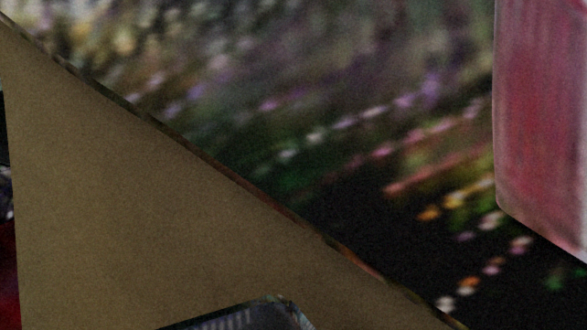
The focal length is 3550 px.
At what distance from the camera does point (577, 116) appear?

2.05 m

camera to point (281, 292) distance pls

2.23 m

I'm wondering how far point (281, 292) is from point (113, 170).

0.18 m

Is point (248, 190) at less than 5 m from the camera?

yes

